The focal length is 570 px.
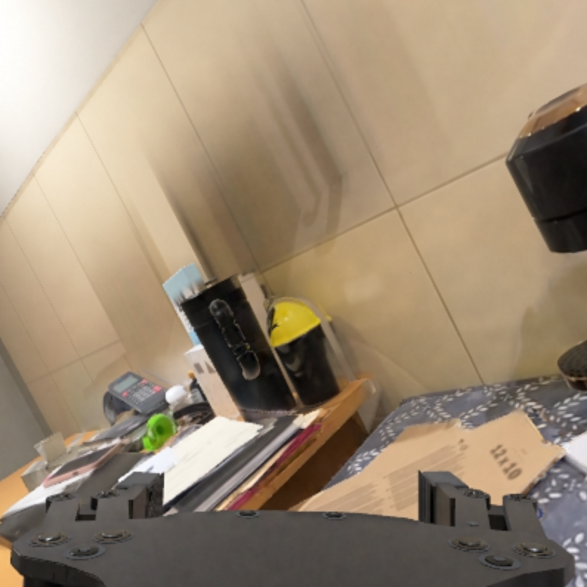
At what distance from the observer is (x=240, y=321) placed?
88.9 cm

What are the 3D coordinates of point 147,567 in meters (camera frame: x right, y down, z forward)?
(-0.021, 0.040, 0.084)

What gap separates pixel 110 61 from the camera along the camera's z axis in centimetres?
103.4

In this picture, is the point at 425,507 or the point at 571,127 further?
the point at 571,127

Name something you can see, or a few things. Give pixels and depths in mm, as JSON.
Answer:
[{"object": "magenta folder", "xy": [283, 456], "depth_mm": 741}, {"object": "pink phone", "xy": [92, 457], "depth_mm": 1119}, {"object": "small black bin", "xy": [320, 376], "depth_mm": 871}]

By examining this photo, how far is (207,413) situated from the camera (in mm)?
1168

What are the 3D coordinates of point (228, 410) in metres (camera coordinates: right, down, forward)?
(-0.121, 0.216, 1.064)

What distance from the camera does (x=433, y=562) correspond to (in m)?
0.089

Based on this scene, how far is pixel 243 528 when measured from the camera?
10.2 cm

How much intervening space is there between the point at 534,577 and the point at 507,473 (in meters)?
0.533

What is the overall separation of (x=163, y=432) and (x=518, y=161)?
0.877 metres

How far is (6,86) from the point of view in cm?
129.2

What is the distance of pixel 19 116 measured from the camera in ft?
4.284

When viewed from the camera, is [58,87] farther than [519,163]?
Yes

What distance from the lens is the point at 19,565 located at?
0.088 meters

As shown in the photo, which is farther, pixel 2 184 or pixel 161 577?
pixel 2 184

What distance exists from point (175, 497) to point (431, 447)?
31.2 centimetres

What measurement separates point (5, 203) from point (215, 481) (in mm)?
1201
